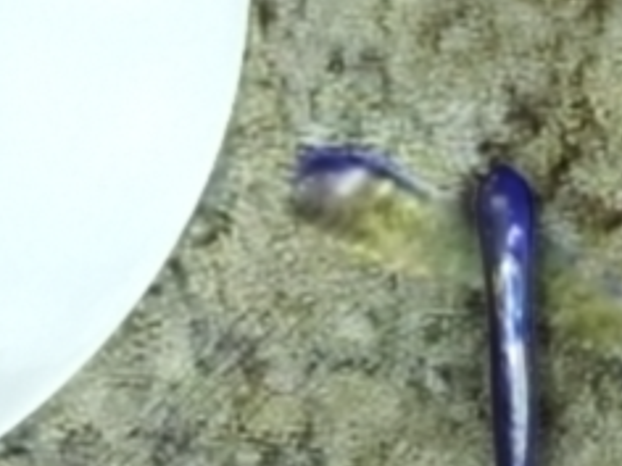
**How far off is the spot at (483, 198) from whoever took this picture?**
Roughly 296 millimeters from the viewpoint.

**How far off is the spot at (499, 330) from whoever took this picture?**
Roughly 294 millimeters from the viewpoint.

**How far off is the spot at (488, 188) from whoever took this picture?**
Roughly 296 millimeters from the viewpoint.

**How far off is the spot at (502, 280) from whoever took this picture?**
Roughly 294 millimeters from the viewpoint.

